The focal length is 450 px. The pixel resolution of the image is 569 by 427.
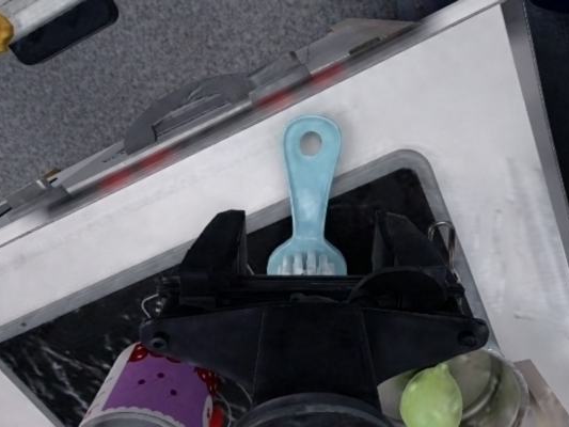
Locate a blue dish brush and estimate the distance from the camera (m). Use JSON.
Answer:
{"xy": [305, 249], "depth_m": 0.220}

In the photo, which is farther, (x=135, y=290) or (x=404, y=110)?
(x=135, y=290)

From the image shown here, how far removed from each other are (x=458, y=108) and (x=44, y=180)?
255 mm

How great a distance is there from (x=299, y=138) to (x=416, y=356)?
11.5 cm

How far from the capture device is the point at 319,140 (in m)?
0.217

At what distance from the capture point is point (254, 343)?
13.4cm

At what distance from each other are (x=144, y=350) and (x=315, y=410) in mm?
194

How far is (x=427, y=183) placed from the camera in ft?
0.717

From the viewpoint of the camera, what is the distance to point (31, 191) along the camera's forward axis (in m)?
0.296

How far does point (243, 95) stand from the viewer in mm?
355

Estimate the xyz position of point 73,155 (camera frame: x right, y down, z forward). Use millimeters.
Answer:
(-418, -115, 898)

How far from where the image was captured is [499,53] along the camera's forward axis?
0.648 ft

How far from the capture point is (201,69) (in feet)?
2.699

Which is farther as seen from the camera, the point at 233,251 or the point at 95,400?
the point at 95,400

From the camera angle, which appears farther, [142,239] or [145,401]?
[142,239]

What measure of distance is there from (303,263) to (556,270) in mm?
142

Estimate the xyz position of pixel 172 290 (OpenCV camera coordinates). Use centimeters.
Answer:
(-3.6, 2.5, 14.6)

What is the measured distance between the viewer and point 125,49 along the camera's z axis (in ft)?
2.669
